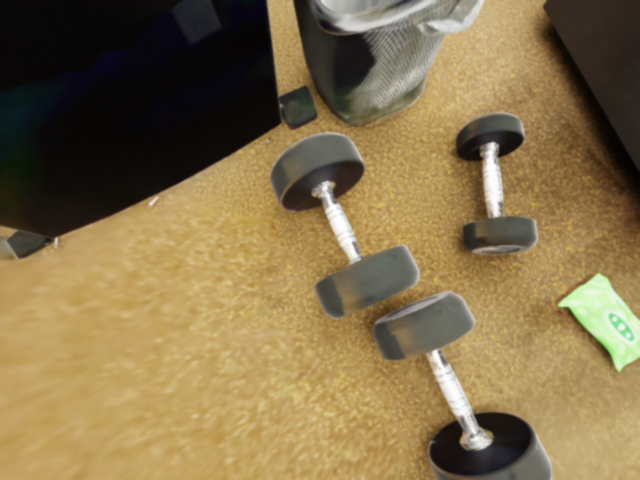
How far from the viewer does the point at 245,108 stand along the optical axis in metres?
0.532

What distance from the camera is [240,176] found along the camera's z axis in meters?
0.621

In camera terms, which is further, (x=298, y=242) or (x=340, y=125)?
(x=340, y=125)

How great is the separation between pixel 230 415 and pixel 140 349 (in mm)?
216

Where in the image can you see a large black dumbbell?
(340, 165)

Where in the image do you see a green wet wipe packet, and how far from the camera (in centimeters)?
[592, 297], 49.5 centimeters

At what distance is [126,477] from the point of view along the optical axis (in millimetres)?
503

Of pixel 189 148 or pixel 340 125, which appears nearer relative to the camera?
pixel 189 148

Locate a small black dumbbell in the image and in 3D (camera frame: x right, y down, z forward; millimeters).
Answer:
(497, 139), at (322, -182, 519)

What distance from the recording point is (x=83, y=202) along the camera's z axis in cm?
53.7

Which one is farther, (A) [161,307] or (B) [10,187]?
(A) [161,307]

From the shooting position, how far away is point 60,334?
1.866ft

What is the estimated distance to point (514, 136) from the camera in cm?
50.8

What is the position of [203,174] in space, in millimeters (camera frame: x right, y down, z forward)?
(-255, -144, 628)

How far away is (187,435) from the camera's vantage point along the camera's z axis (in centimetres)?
51.2

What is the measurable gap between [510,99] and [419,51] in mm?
293

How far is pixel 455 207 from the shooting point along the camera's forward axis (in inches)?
22.59

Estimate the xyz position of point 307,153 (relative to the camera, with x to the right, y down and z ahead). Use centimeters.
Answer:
(-1.9, -13.3, 44.0)

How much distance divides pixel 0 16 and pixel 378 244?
556mm

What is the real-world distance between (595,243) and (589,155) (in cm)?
18.4
